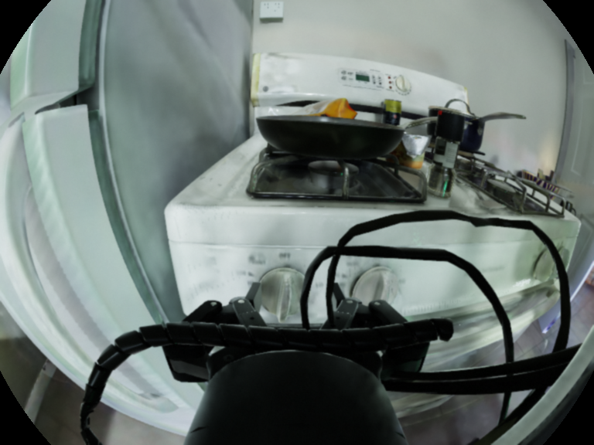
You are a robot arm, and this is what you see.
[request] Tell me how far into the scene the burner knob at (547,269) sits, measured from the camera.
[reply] 20.8 cm
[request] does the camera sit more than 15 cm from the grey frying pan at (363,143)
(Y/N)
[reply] Y
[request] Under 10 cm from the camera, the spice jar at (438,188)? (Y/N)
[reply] N
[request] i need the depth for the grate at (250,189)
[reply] 24.2 cm
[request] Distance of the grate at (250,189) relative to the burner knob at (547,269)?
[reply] 48.0 cm
